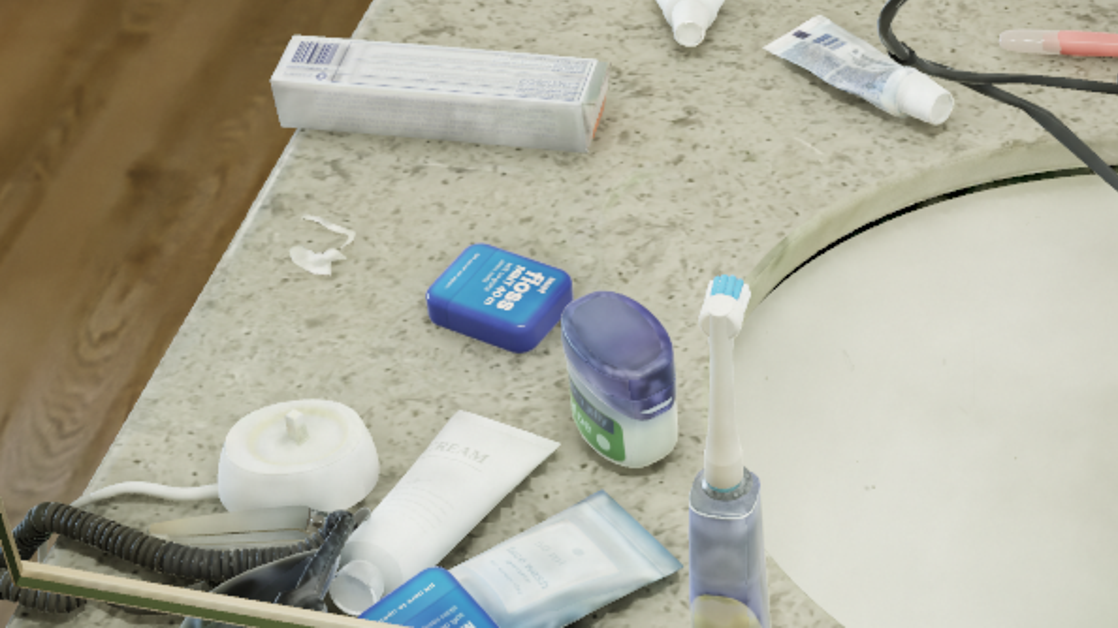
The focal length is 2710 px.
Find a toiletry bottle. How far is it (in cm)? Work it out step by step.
Location: (616, 378)
Opposite edges: (609, 291), (635, 467)
Span in the image = √((635 − 609)² + (467 − 291)²) = 178 px
Real span ≈ 6.9 cm
Distance from the camera = focal length × real span / span in the image = 2710 × 6.9 / 178 = 105.1 cm
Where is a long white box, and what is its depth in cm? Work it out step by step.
Location: (426, 98)
Opposite edges: (271, 78), (603, 107)
Span in the image = √((603 − 271)² + (107 − 78)²) = 333 px
Real span ≈ 15.2 cm
Distance from the camera = focal length × real span / span in the image = 2710 × 15.2 / 333 = 123.7 cm
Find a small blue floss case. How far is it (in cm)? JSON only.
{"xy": [522, 301], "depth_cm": 111.3}
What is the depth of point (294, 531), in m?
1.034
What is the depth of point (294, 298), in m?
1.146
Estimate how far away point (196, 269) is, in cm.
245.0
